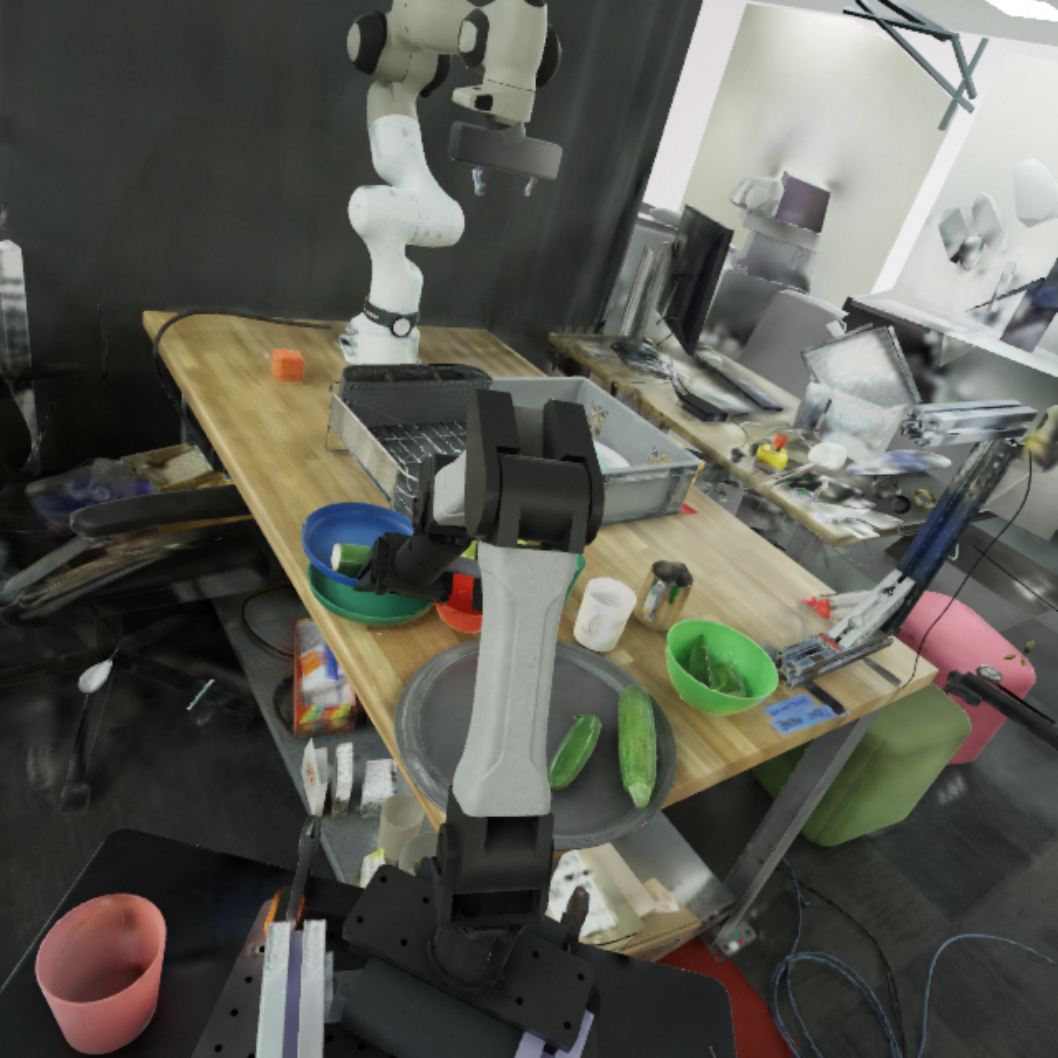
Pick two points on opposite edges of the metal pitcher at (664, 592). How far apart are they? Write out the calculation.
True size ≈ 11.0 cm
Opposite edges: (651, 626), (676, 562)
Apparent size = √((676 − 651)² + (626 − 562)²) = 69 px
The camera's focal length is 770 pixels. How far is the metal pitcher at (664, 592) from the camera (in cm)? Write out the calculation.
Depth = focal length × true size ÷ apparent size = 770 × 11.0 ÷ 69 = 122.8 cm
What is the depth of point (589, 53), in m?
2.02
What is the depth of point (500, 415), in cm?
57.3
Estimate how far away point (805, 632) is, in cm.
127.9
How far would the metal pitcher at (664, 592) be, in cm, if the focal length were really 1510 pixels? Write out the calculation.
Depth = focal length × true size ÷ apparent size = 1510 × 11.0 ÷ 69 = 240.7 cm
